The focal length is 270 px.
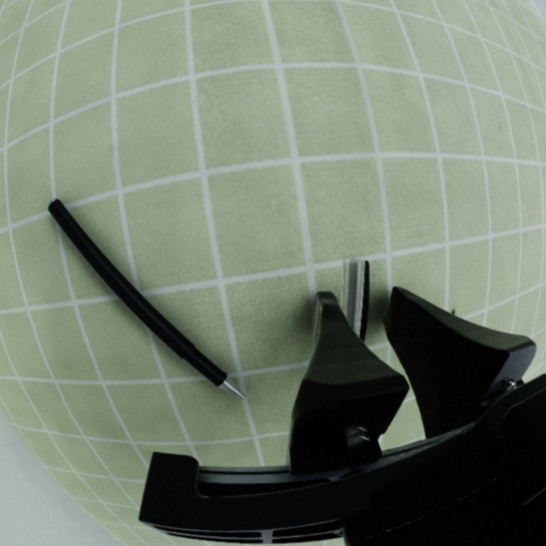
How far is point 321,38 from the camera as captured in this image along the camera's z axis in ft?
0.313

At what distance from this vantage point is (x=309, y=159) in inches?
4.28

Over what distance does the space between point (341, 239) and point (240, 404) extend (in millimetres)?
97

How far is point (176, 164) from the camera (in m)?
0.103

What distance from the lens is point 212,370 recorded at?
11.6cm

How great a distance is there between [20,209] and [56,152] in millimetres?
38

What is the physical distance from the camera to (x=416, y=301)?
10.0 centimetres

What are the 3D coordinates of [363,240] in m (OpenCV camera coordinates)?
(0.042, -0.015, 0.118)

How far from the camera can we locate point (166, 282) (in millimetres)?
114

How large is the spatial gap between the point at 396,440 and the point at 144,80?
259 millimetres

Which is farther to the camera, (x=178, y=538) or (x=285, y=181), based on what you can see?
(x=178, y=538)

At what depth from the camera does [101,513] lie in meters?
0.151

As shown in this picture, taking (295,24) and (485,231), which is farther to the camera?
(485,231)

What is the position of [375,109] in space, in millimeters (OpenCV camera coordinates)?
(49, -76, 105)

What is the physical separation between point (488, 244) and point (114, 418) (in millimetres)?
248

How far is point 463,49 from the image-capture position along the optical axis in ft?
0.328

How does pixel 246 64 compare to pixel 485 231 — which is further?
pixel 485 231
